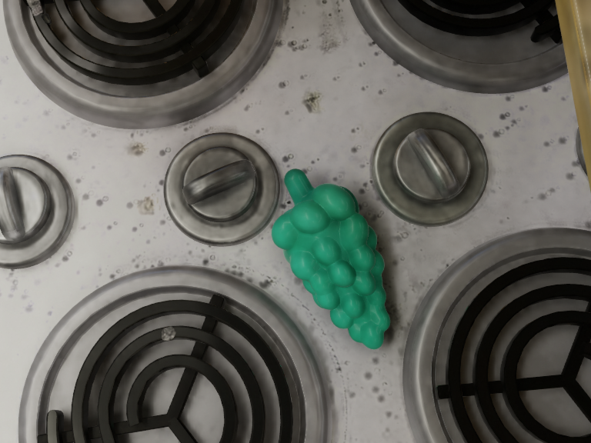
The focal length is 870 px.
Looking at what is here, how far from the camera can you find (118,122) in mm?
403

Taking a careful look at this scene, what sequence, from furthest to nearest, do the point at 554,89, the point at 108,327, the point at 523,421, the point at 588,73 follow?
the point at 554,89, the point at 108,327, the point at 523,421, the point at 588,73

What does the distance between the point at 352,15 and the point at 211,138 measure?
0.092m

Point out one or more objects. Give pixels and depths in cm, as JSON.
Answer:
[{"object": "green toy", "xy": [325, 230], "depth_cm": 36.1}, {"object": "hob knob", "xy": [225, 181], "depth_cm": 38.1}]

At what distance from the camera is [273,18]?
0.410 metres

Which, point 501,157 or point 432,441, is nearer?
point 432,441

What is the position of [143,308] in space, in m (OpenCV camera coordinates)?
(-0.065, 0.037, 0.371)

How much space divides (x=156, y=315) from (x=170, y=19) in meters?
0.136

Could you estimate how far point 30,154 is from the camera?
1.334 feet

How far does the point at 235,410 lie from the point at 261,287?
0.058 meters

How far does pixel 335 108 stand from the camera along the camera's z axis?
0.408 meters

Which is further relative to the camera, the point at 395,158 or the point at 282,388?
the point at 395,158

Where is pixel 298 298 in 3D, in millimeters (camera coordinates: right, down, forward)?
(2, 34, 388)

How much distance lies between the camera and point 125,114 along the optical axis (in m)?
0.399

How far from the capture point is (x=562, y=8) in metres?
0.159

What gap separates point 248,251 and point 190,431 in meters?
0.083

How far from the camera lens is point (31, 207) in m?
0.389

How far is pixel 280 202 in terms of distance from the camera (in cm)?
39.9
